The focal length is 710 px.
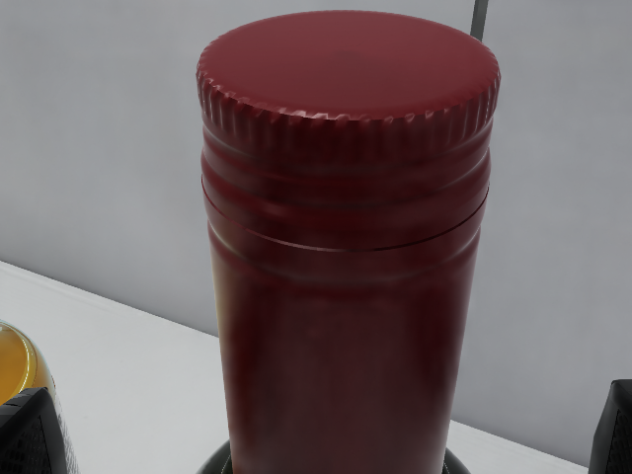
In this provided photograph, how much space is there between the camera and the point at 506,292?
28.2 centimetres

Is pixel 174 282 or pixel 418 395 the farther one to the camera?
pixel 174 282

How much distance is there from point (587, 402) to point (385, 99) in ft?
0.89

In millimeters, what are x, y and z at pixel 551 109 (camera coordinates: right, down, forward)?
(78, -42, 234)

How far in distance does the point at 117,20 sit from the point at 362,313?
0.864ft

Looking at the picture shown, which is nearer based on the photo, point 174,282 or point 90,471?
point 90,471

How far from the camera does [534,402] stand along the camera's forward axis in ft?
1.01

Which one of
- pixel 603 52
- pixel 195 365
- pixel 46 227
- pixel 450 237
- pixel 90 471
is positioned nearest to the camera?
pixel 450 237

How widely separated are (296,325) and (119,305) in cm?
34.8

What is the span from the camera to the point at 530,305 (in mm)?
280

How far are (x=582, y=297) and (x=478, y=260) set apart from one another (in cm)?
4.1

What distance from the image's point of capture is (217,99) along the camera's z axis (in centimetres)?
6.2

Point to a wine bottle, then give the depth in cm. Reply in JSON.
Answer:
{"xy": [364, 368], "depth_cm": 7.1}

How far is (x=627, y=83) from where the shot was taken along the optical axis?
220 millimetres

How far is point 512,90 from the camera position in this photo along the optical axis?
0.24 m

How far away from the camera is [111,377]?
13.92 inches

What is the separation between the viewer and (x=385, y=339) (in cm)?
7.0

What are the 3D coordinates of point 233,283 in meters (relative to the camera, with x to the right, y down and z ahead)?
(-0.008, 0.005, 0.072)
